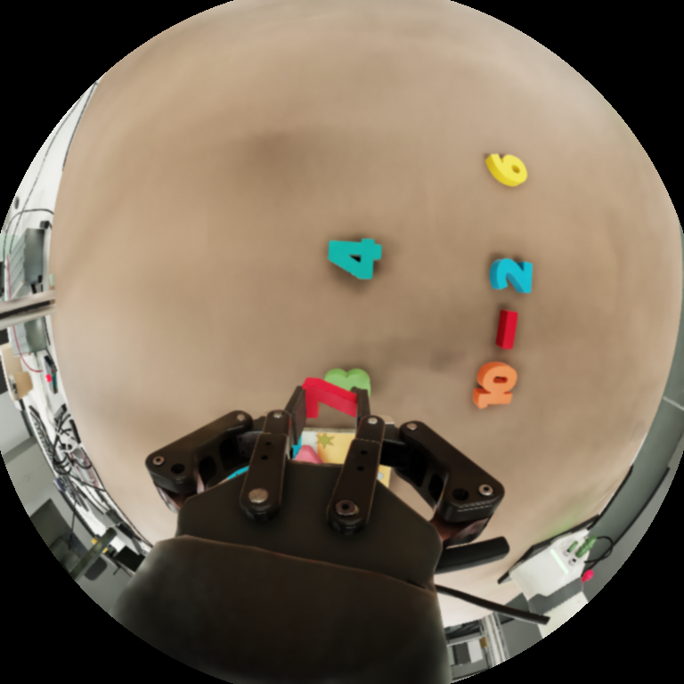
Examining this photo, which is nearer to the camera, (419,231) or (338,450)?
(419,231)

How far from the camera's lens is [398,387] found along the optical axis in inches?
7.91

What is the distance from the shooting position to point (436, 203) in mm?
165

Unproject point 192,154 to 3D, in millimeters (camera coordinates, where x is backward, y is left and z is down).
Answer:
(-161, 146, -184)

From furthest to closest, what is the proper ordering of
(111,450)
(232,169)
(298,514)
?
1. (111,450)
2. (232,169)
3. (298,514)

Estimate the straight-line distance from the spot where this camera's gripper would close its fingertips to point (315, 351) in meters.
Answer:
0.051

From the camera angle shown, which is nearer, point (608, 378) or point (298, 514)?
point (298, 514)

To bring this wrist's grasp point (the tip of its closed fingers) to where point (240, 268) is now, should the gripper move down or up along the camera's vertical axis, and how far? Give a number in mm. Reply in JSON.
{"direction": "up", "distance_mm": 100}

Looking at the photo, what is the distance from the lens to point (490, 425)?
8.07 inches

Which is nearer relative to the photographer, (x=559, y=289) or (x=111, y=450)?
(x=559, y=289)

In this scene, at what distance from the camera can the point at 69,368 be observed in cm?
23.5

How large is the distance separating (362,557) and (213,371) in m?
0.207

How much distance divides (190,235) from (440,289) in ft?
0.729

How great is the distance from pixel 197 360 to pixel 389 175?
0.235 meters

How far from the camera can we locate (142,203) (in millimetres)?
174

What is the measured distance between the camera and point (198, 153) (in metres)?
0.161

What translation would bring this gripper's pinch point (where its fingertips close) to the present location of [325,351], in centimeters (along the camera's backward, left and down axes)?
(-3.7, 0.7, -3.2)

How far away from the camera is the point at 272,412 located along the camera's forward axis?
0.377ft

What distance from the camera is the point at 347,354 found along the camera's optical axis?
7.75 inches

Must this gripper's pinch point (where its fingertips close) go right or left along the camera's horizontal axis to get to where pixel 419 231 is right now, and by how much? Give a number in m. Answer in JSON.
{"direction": "right", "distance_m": 0.066}

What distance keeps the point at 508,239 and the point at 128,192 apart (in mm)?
396

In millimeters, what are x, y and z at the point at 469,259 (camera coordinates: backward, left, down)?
(-173, -103, -66)

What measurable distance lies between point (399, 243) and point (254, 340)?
0.462ft

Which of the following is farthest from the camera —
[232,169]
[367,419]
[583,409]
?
[583,409]

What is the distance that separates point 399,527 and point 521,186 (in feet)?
0.861

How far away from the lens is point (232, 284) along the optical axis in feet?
0.622

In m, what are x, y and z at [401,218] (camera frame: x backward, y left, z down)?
(-0.170, -0.045, -0.095)
